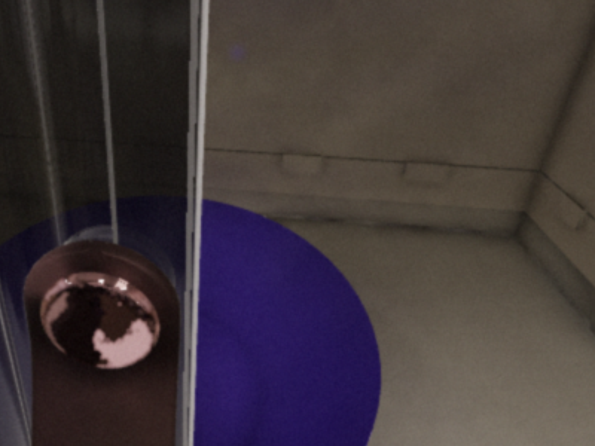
<question>Has pixel x=484, y=211 got more than 32 inches of space between it and the camera? Return a boolean.</question>
<answer>false</answer>
<question>Distance from camera: which is greater, pixel x=284, y=284 or pixel x=570, y=318?</question>
<answer>pixel x=570, y=318</answer>
<question>which of pixel x=482, y=428 and pixel x=533, y=194 does the camera see from farther away</question>
<answer>pixel x=533, y=194</answer>
<question>From this vantage point, how far off is pixel x=354, y=122, in inches? Leave out the unit.</question>
<answer>14.2</answer>
